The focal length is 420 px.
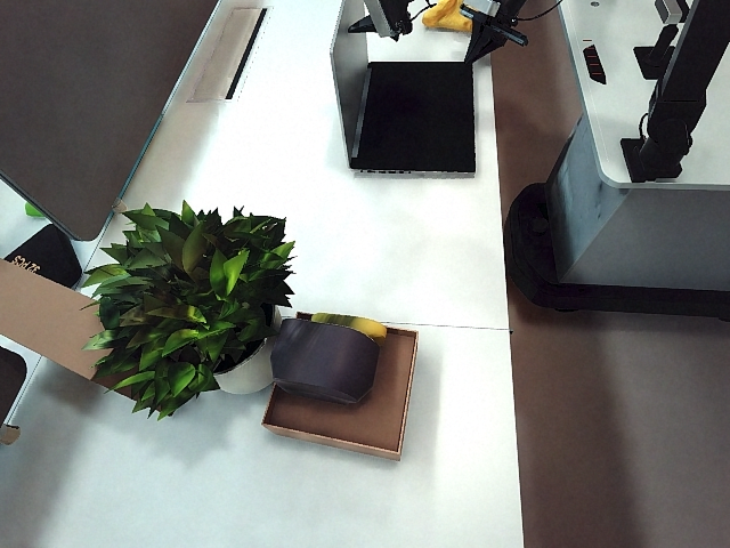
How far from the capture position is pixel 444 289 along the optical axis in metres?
0.64

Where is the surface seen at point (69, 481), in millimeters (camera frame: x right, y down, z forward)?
(-386, 270, 542)

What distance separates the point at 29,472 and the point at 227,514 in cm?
28.3

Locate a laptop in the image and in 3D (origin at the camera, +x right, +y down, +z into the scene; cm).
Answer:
(414, 106), at (9.9, -33.4, 83.1)

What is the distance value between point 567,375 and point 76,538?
1.26 metres

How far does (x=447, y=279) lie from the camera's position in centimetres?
64.8

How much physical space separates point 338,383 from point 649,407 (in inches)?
47.08

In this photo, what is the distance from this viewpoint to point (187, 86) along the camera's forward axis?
3.144 feet

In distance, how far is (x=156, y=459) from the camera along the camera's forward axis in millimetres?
547

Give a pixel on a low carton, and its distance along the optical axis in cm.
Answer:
(387, 452), 47.2 cm

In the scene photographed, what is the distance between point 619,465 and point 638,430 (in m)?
0.12

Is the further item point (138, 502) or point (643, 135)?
point (643, 135)

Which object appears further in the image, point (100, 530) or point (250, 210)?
point (250, 210)

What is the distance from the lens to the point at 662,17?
77.9 centimetres

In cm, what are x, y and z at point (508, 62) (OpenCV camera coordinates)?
(72.3, -106.8, 210.0)

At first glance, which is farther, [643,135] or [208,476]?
[643,135]

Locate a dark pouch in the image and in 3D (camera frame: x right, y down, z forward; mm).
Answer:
(316, 367), at (-53, 102, 458)

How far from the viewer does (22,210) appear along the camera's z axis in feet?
2.62

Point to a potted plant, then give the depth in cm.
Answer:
(227,323), 40.9 cm

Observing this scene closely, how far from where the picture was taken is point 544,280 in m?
1.29

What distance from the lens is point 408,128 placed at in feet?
2.63
